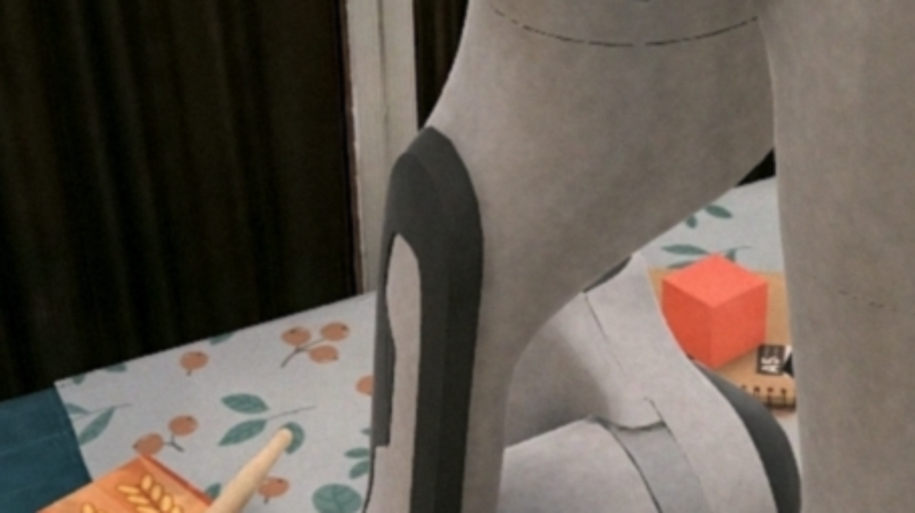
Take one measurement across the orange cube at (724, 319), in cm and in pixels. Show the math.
Physical size ≈ 6.8 cm
Edges: (696, 262), (742, 353)
Size in the image = sqrt((742 - 696)^2 + (353 - 262)^2) = 102 px
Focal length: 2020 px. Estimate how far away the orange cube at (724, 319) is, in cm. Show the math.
Distance from the camera = focal length * physical size / size in the image = 2020 * 6.8 / 102 = 134.7 cm
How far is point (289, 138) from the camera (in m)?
1.60
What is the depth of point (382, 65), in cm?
155.0
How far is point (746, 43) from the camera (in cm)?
60.4
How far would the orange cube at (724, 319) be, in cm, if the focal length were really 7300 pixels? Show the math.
Distance from the camera = focal length * physical size / size in the image = 7300 * 6.8 / 102 = 486.7 cm
